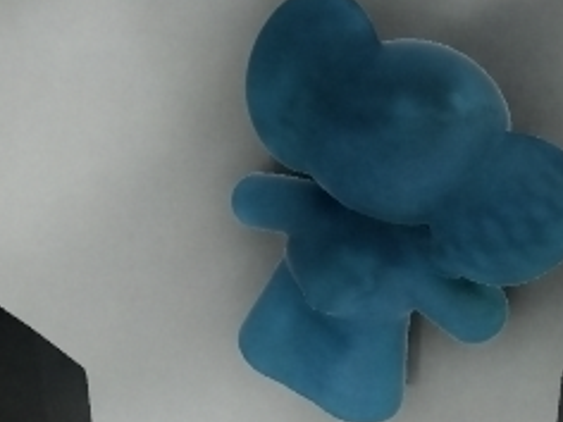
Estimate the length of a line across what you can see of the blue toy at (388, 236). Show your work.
True span ≈ 7.6 cm
Edge pixels: (248, 111), (498, 335)
Apparent span = √((498 - 248)² + (335 - 111)²) = 336 px
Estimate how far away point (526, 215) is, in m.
0.133
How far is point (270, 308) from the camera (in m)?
0.165
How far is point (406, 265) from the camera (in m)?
0.146
